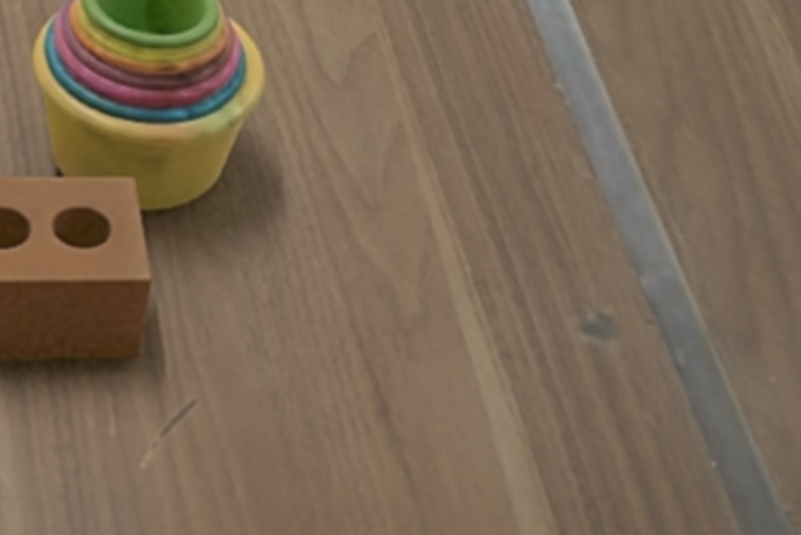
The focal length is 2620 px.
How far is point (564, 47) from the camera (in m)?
1.091
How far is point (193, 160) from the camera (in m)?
0.967
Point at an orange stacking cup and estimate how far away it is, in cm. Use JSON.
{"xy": [129, 67], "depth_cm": 94.4}
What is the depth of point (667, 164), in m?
1.041
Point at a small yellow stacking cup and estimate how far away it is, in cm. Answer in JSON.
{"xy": [117, 45], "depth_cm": 94.4}
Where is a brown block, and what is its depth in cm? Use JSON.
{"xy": [47, 298], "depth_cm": 90.0}
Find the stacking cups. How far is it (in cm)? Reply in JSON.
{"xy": [175, 158], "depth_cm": 96.2}
